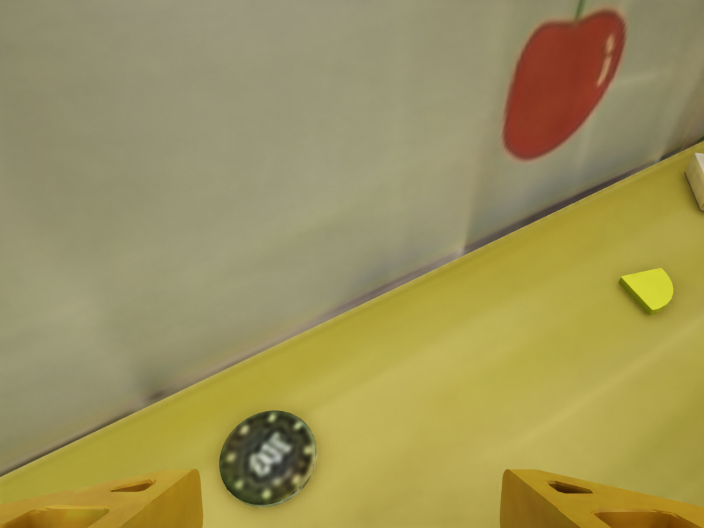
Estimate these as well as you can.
I'd like the distance from the camera to the yellow quarter circle tile seen at (652, 290).

0.256 metres.

The surface at (590, 300): how much farther than the black poker chip seen at (251, 452)?

0.060 metres.

Would the surface at (427, 346) be more than 0.46 metres from the camera in this shot? Reply YES or NO.

NO.

